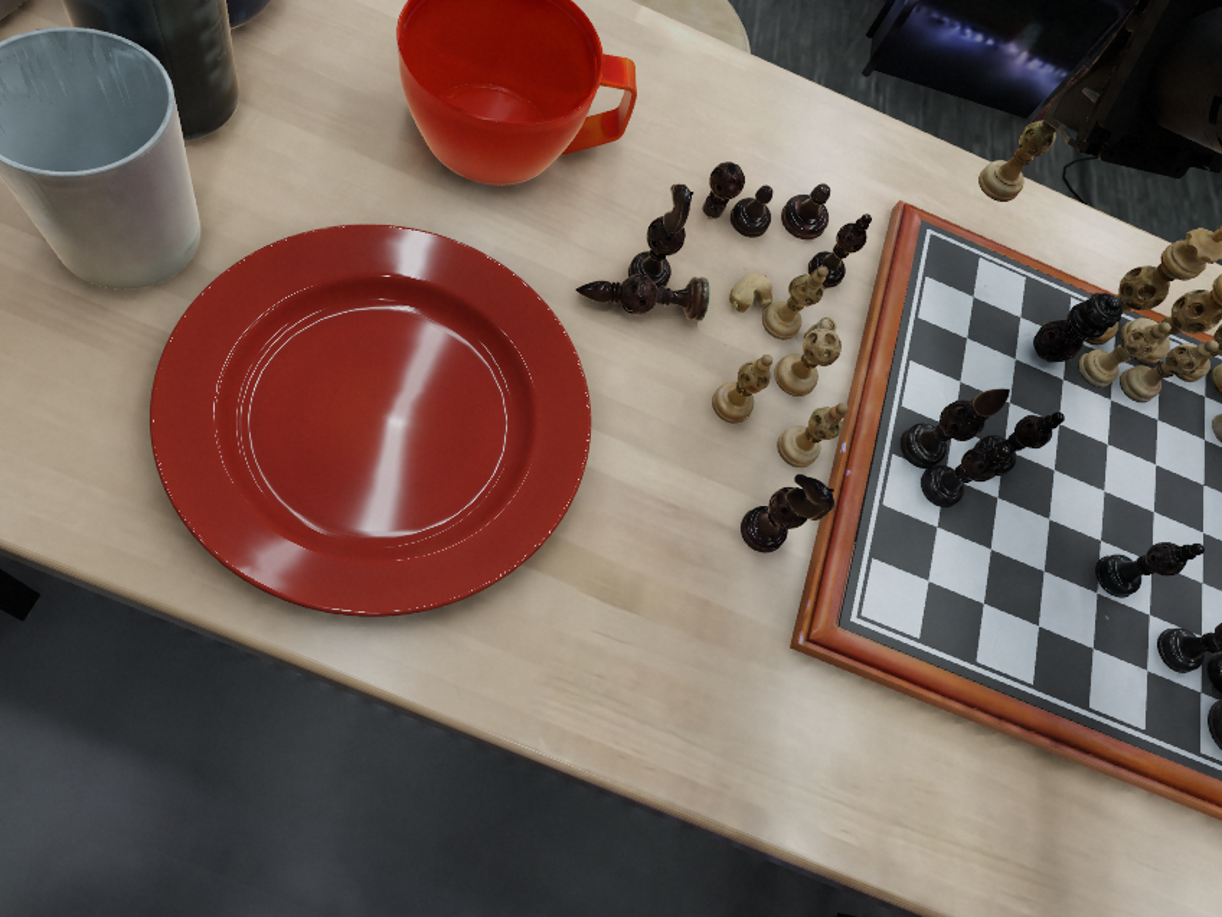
Q: What gripper opening do I need for the white cup, in meters? Just the number.
A: 0.099
Q: Let's figure out how wide the red plate at (467, 433) is. [meters] Just the number.
A: 0.255
Q: Which is closest to the camera between the red container at (458, 92) and the white cup?
A: white cup
Q: distance from camera to the red plate at (467, 433), in meters? Just the number.
A: 0.541
